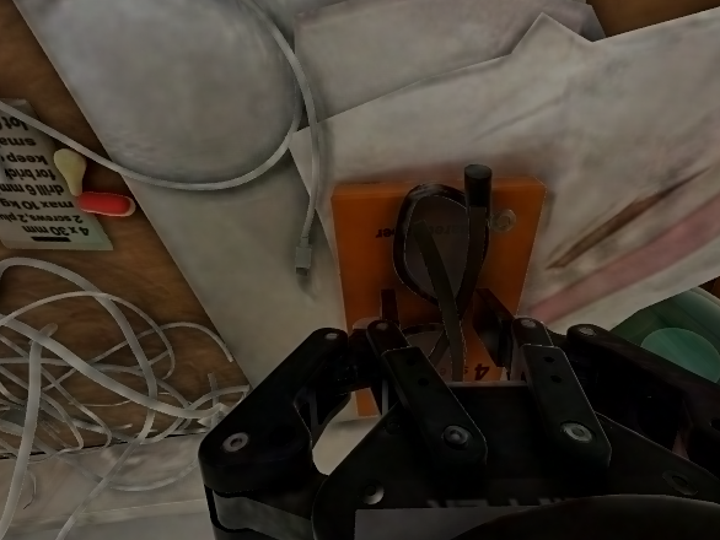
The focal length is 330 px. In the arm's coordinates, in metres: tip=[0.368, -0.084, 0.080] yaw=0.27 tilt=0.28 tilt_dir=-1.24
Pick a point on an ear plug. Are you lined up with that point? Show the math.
Ear plug: pixel (69, 158)
Spot straight below the gripper: (431, 297)
Offset right in the picture ≈ -0.173 m
Offset up in the picture ≈ 0.070 m
Picture right, in the arm's axes = (cos(yaw), sin(yaw)) = (cos(0.27), sin(0.27)) = (0.964, 0.267)
Picture up, in the arm's axes = (-sin(yaw), cos(yaw)) = (-0.267, 0.964)
Move = offset right · picture right + offset up · picture up = -0.173 · (0.964, 0.267) + 0.070 · (-0.267, 0.964) = (-0.185, 0.021) m
New position = tip + move = (0.368, -0.084) + (-0.185, 0.021) = (0.183, -0.063) m
Distance to move = √((-0.185)² + 0.021²) = 0.186 m
Lined up (within 0.02 m)? 0.186 ≥ 0.02, so no
